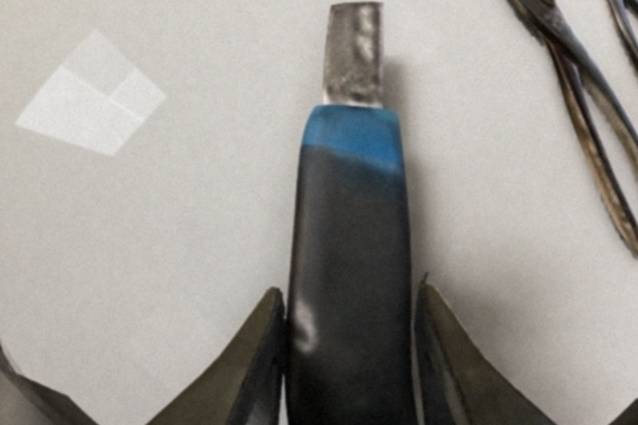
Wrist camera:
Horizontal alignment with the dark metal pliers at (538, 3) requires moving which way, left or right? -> Right
